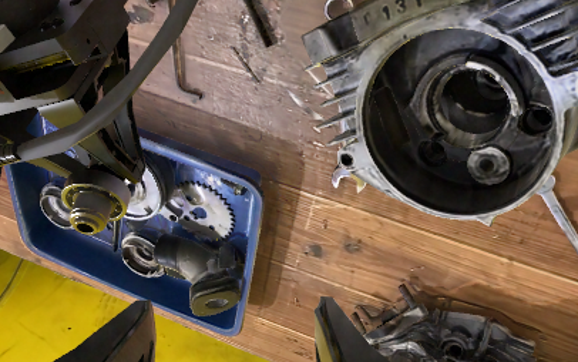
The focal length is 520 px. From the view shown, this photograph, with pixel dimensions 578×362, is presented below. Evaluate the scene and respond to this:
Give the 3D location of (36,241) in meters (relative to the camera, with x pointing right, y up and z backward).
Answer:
(-0.292, -0.070, -0.601)

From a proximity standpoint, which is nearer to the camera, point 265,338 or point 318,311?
point 318,311

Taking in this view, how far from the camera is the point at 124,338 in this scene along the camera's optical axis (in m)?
0.121

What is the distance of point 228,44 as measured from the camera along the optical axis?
16.07 inches

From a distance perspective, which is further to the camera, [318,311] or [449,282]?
[449,282]

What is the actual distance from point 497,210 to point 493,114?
0.292 feet

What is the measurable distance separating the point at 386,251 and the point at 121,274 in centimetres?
30.2

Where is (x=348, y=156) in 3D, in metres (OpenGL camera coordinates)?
(0.031, 0.013, -0.280)

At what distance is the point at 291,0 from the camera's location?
37.1cm

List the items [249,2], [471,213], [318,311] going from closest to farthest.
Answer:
[318,311] → [471,213] → [249,2]

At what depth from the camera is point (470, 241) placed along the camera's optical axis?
0.432m

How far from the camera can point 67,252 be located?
23.55 inches

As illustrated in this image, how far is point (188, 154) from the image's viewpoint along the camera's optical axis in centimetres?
43.8

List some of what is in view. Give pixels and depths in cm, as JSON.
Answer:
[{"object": "metal shaft", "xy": [100, 184], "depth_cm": 27.0}, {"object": "intake elbow", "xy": [221, 287], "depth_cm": 49.0}, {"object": "hex key", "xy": [178, 69], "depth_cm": 43.1}, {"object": "sprocket", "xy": [208, 198], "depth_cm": 50.1}]

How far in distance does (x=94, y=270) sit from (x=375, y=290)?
1.028ft

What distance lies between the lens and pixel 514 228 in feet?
1.350

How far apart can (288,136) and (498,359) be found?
25.5cm

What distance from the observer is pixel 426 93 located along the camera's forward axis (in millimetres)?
270
